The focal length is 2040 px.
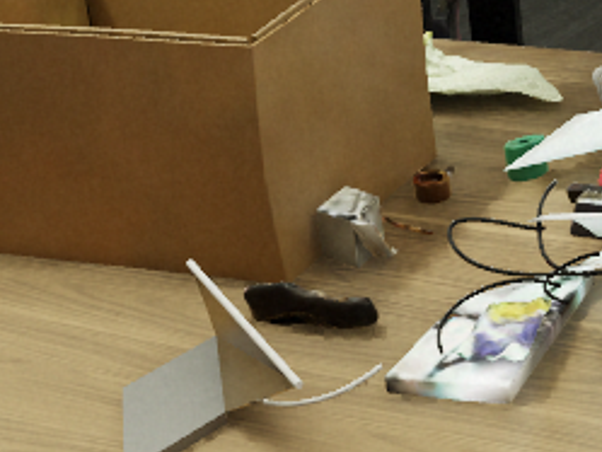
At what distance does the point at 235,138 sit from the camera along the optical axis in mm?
2051

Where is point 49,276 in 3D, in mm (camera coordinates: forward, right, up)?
(2204, -268, -54)

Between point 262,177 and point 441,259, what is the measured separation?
0.21 m

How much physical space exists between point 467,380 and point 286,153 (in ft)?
1.26

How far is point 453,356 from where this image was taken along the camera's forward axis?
1859 millimetres

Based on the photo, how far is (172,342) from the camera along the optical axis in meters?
2.01

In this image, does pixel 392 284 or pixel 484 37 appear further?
pixel 484 37

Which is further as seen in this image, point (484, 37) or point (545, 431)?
point (484, 37)

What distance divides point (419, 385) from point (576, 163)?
22.15 inches

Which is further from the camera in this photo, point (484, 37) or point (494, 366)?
point (484, 37)

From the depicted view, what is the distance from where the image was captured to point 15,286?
7.190ft

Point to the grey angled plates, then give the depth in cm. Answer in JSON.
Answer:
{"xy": [194, 380], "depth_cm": 190.1}

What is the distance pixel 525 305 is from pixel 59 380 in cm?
45.2

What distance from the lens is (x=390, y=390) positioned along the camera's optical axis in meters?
1.85

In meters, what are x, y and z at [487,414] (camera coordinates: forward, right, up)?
(1.791, 0.164, -0.166)

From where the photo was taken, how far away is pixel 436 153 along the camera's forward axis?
2.38m

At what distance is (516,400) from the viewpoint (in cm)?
180.8

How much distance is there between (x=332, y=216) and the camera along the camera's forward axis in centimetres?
211.3

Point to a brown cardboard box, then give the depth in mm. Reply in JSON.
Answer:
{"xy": [242, 143], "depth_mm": 2049}
